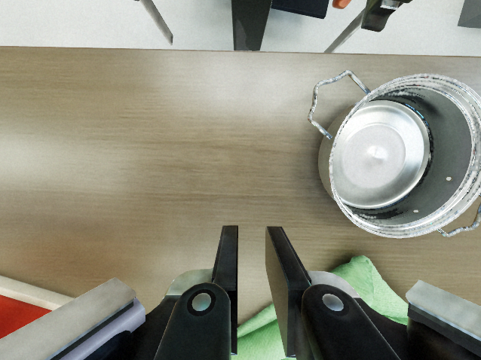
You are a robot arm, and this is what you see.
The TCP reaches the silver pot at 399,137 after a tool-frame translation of 11.5 cm to the right, 5.5 cm up and 5.3 cm forward.
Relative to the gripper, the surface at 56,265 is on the left.
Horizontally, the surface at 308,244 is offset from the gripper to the right.
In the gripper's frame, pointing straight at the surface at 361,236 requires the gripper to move down.
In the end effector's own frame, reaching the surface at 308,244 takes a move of 5.3 cm to the right, 3.5 cm down and 6.0 cm forward.
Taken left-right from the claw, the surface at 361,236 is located 9.7 cm to the right.
